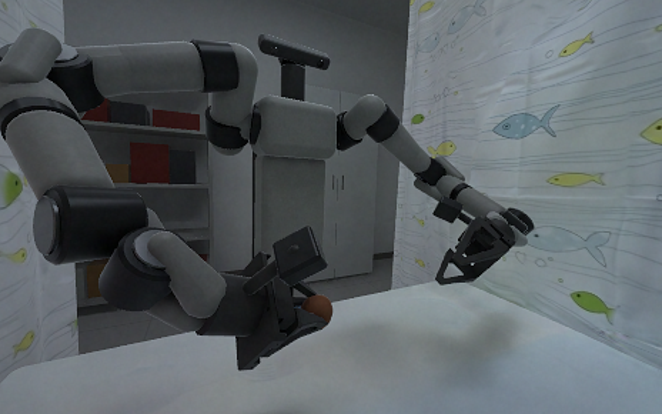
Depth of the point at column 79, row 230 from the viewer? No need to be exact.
Around 22 cm
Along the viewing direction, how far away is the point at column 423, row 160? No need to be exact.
Around 75 cm
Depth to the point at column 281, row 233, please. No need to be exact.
Around 67 cm
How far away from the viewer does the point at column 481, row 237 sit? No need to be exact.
Around 42 cm
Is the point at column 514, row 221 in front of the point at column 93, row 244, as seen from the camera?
Nope
